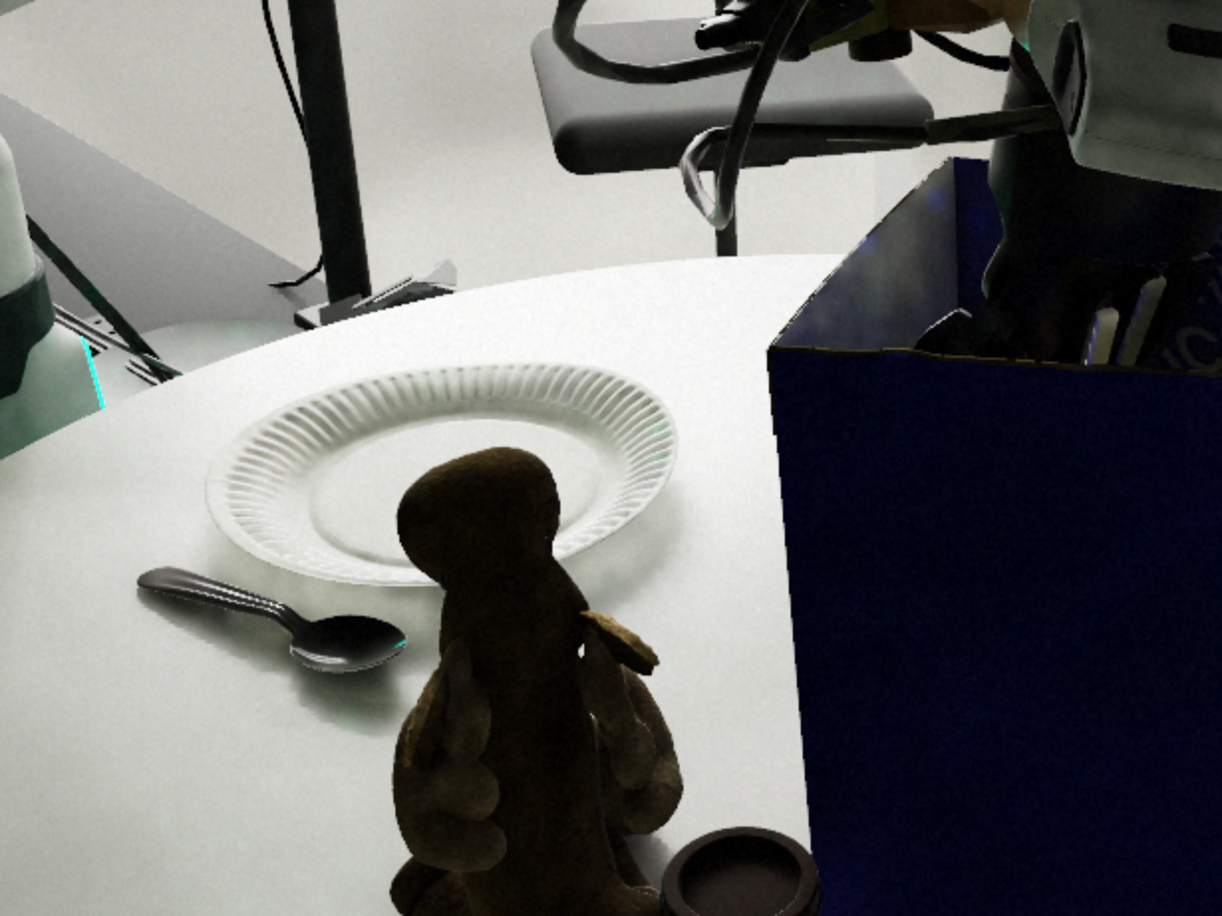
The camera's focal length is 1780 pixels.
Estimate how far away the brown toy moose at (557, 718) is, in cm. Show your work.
Actual size ~ 7.8 cm
Opposite edges: (407, 716), (665, 721)
Size in the image = sqrt((665 - 407)**2 + (721 - 716)**2) = 258 px
Depth = focal length * actual size / size in the image = 1780 * 7.8 / 258 = 53.8 cm
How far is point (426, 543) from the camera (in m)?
0.53
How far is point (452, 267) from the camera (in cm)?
116.6
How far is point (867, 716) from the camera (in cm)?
56.1
